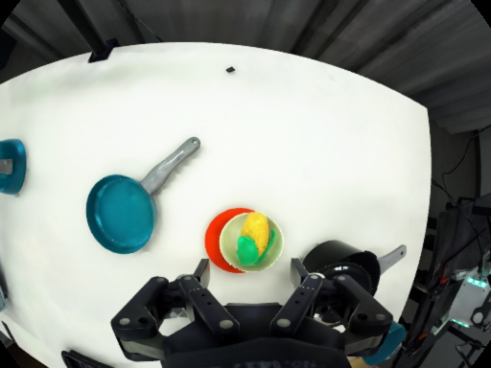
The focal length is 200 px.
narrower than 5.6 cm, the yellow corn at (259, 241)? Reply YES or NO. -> YES
